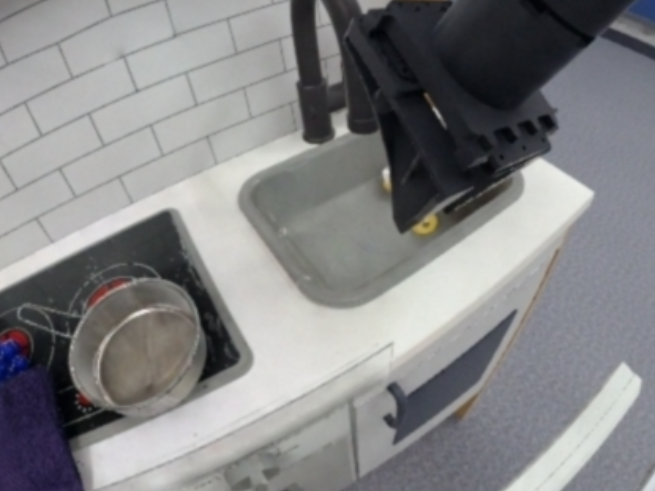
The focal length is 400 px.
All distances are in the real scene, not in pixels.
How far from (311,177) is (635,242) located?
3.948 feet

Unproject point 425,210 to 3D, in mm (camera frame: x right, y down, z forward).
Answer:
(49, -17, 196)

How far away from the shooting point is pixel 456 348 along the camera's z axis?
348 millimetres

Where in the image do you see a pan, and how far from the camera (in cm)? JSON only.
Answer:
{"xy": [134, 321], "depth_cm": 27.1}

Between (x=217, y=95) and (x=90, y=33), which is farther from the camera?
(x=217, y=95)

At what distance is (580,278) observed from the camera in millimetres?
990

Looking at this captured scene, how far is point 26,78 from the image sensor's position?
0.242m

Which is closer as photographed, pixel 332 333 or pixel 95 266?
pixel 332 333

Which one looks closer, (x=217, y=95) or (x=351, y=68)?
(x=351, y=68)

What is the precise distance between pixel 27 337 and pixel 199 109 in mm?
267

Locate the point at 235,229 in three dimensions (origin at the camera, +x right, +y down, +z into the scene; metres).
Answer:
(-0.079, -0.013, 0.338)

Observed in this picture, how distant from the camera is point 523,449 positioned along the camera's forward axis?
2.375ft

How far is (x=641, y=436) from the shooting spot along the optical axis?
0.667m

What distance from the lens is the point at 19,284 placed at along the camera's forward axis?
0.305 meters

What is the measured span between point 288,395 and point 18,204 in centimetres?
30.9

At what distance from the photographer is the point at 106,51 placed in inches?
10.69

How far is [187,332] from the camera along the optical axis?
0.863ft

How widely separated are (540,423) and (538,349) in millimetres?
192
